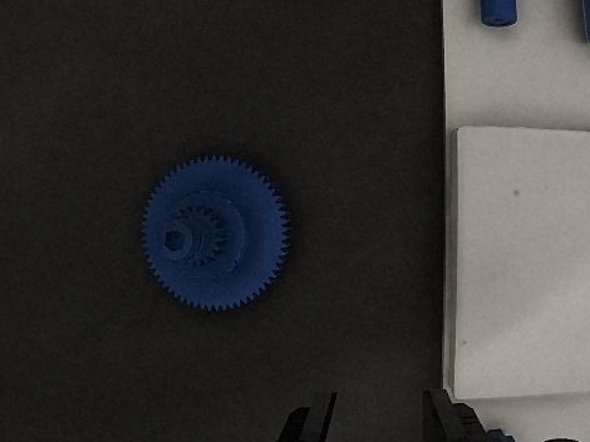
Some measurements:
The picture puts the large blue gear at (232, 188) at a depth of twenty centimetres.
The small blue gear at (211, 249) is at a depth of eighteen centimetres.
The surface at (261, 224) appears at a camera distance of twenty centimetres.
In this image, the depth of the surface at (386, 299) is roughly twenty centimetres.
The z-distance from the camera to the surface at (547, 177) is seventeen centimetres.
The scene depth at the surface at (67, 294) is twenty-two centimetres.
